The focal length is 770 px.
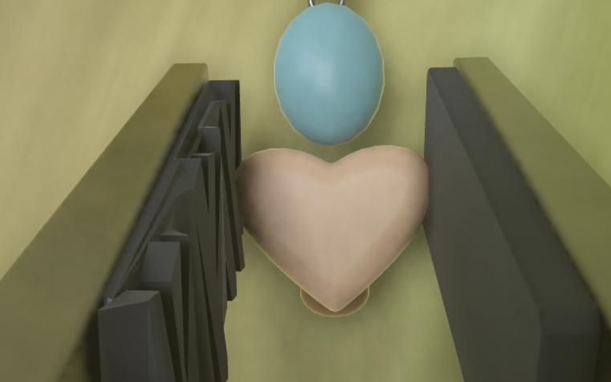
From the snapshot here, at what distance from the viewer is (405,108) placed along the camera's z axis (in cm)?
10.9

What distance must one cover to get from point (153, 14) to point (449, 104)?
0.06 metres

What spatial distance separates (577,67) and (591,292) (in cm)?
7.4

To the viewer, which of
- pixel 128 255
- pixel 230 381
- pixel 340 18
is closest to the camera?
pixel 128 255

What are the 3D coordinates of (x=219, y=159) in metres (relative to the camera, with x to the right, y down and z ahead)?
(-0.007, -0.003, 0.066)

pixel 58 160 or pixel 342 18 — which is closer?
pixel 342 18

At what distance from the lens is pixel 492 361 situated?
5.3 cm

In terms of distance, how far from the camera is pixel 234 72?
0.11 meters

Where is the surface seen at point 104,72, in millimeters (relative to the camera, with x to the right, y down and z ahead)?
(-29, -17, 110)

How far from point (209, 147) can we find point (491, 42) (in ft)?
0.19

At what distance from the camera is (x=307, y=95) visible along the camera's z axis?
0.279ft

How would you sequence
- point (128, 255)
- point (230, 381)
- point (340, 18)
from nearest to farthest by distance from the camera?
point (128, 255) → point (340, 18) → point (230, 381)

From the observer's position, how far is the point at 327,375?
0.352 ft

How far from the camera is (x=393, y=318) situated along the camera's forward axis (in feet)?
0.35

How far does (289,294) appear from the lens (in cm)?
10.8

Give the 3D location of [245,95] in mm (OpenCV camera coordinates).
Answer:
(-9, -14, 109)

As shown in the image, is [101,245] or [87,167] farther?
[87,167]

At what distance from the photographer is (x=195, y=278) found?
58 mm

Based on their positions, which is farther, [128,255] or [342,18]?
[342,18]

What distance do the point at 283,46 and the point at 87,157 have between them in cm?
3.8

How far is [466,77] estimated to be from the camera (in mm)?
77

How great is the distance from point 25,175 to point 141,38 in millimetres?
26
